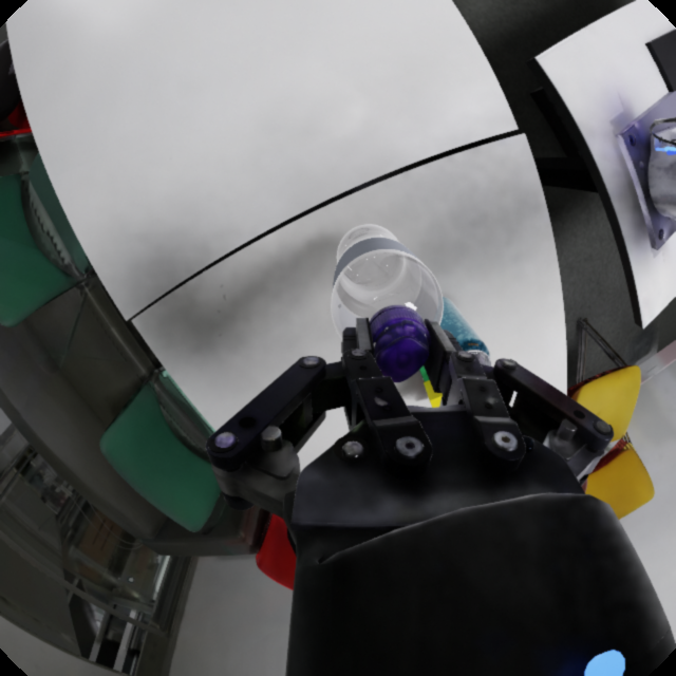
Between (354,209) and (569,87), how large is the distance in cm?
42.3

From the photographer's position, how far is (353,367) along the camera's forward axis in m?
0.113

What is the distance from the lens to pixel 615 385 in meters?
0.860

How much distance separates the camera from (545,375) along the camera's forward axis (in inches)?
21.66

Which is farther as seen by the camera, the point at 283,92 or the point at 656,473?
the point at 656,473

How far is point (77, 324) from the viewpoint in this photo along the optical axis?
899 millimetres

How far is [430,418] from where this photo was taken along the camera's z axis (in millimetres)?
88

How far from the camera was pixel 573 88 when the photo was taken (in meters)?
0.286

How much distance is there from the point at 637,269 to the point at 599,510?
0.695 m

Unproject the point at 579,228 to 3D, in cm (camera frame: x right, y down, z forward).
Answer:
(108.0, -48.9, 106.8)

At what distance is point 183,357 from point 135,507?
3.996 ft

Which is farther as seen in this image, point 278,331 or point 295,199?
point 278,331

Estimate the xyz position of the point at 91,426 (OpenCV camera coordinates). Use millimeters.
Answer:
(-1119, 400, 1091)

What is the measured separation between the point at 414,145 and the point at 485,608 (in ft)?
1.536

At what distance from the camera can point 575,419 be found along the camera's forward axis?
8.3 cm

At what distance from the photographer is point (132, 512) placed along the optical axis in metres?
1.142

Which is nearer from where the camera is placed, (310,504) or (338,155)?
(310,504)
